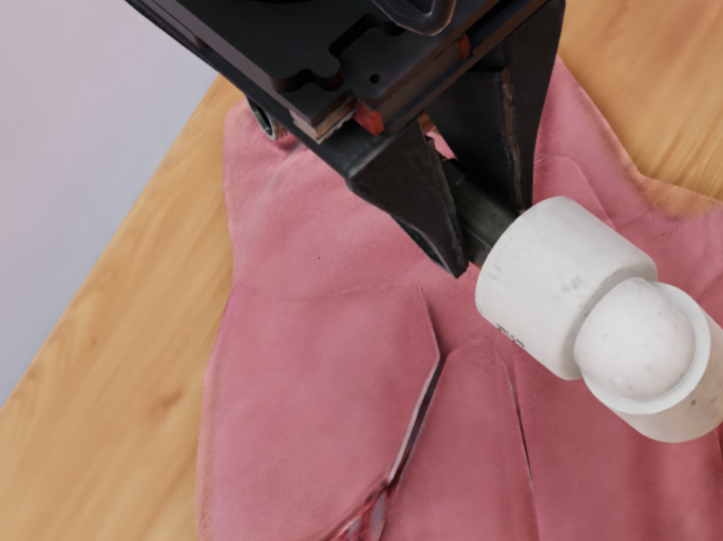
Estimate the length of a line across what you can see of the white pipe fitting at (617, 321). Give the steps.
True size: about 3.4 cm
Edges: (571, 379), (657, 271)
Size in the image = sqrt((657 - 571)^2 + (379 - 271)^2) = 138 px
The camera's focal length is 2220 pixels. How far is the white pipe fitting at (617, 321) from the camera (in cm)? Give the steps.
Depth = focal length * true size / size in the image = 2220 * 3.4 / 138 = 54.7 cm
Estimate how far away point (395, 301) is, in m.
0.788
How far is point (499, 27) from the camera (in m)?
0.511
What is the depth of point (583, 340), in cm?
54.0
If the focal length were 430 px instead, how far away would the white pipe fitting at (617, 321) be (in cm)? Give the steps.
Depth = focal length * true size / size in the image = 430 * 3.4 / 138 = 10.6 cm
